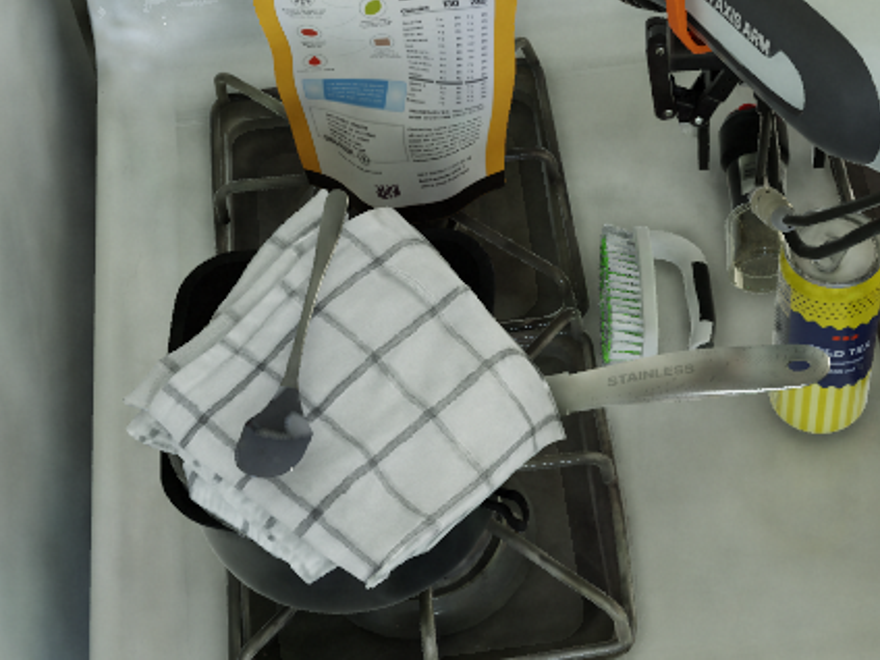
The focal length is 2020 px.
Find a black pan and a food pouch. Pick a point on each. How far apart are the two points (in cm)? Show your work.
Black pan: pixel (586, 387), depth ≈ 102.6 cm
Food pouch: pixel (393, 52), depth ≈ 114.2 cm
Offset in the image plane ≈ 21.2 cm
Depth offset = 114.2 - 102.6 = 11.6 cm
Total distance = √(offset in the image plane² + depth offset²) = √(21.2² + 11.6²) = 24.2 cm
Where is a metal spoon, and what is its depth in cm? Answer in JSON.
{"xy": [291, 432], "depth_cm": 96.1}
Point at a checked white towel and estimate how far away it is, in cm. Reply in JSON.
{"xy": [391, 430], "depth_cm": 96.2}
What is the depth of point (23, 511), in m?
1.105
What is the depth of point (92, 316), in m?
1.381
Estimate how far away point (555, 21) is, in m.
1.365
